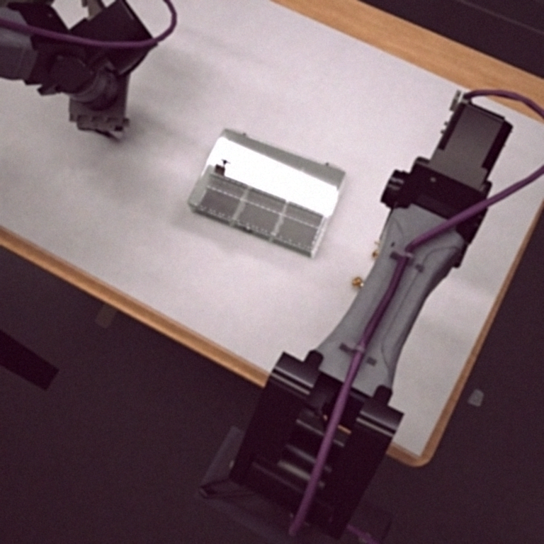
range the spot at pixel (113, 173) to the spot at pixel (142, 129) (meters):
0.079
depth at the spot at pixel (501, 219) (meters):
1.023
the spot at pixel (142, 129) camera distance (meters):
1.089
depth at the spot at pixel (113, 173) (meters):
1.067
